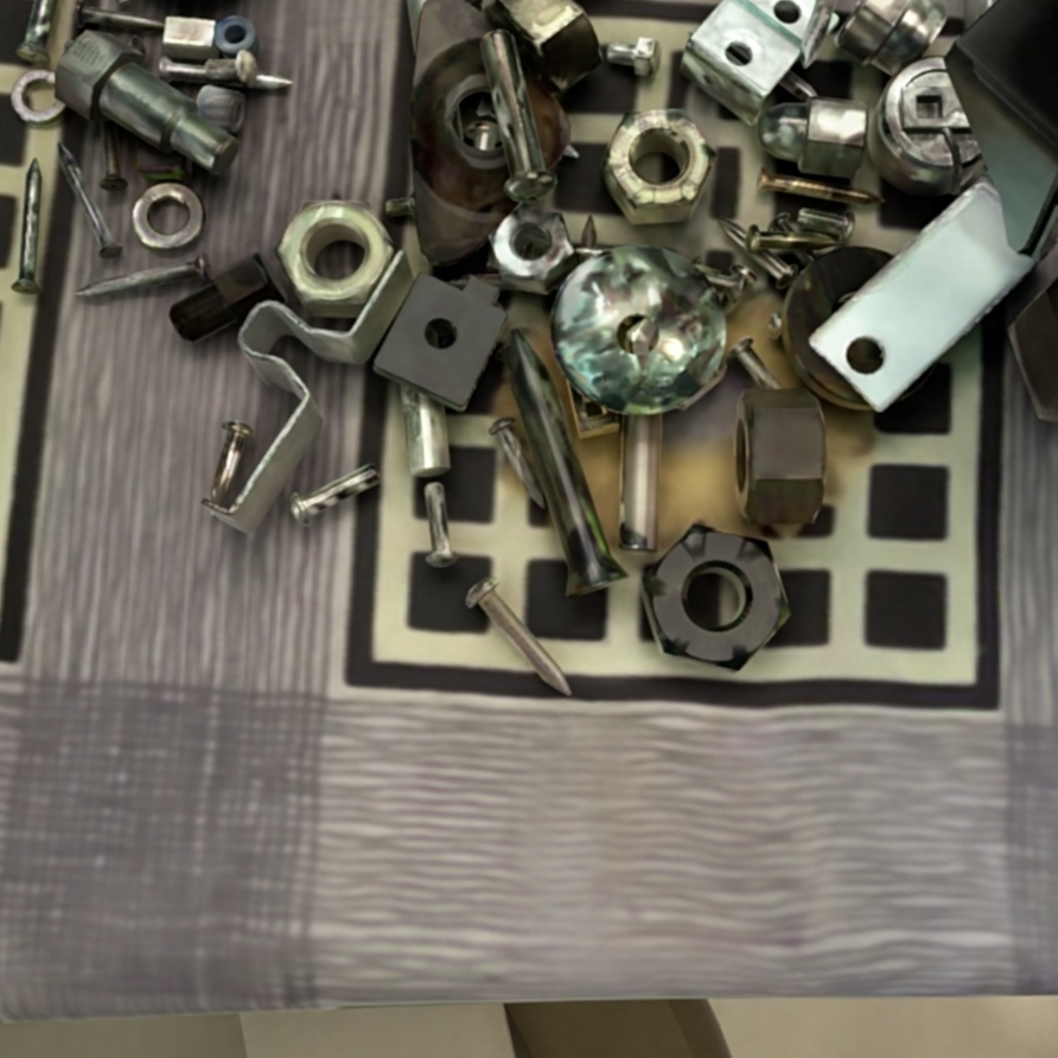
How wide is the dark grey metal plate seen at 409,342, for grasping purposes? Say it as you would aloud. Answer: Two centimetres.
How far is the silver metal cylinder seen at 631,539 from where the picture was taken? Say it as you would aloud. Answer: Twenty-five centimetres.
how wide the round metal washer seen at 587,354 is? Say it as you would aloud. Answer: Three centimetres.
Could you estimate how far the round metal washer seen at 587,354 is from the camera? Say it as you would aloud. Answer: Twenty-five centimetres.
